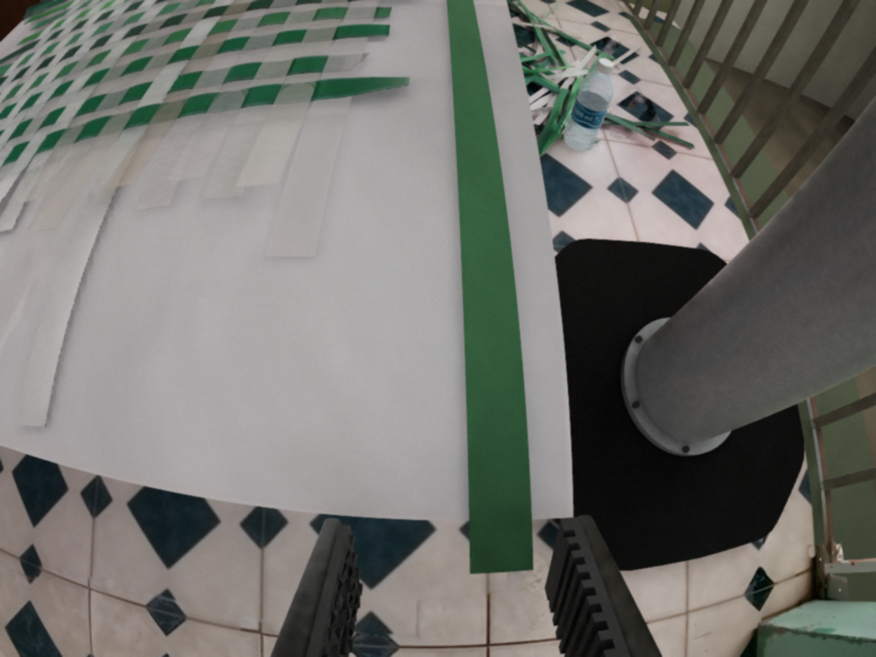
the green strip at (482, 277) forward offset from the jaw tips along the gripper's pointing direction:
7.0 cm
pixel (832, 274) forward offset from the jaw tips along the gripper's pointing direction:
16.6 cm
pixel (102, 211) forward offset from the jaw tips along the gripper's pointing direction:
8.5 cm
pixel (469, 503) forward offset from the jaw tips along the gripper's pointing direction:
2.3 cm
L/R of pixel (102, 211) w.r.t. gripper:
Left
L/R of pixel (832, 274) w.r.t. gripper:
Right
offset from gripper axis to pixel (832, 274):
29.1 cm to the right / 4.5 cm up
